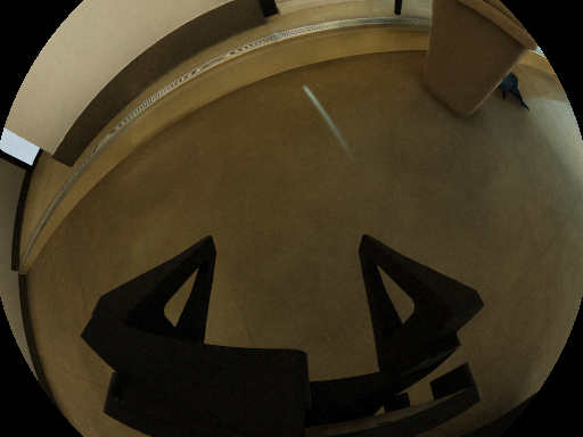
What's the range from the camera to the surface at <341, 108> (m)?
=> 0.356 metres
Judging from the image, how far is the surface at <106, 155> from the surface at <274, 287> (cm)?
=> 60.3 centimetres
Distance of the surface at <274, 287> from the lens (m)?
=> 0.304 metres
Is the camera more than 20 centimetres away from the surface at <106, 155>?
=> Yes
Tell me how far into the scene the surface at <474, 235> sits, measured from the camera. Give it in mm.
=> 256 millimetres
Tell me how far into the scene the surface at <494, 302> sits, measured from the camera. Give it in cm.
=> 21.8 centimetres
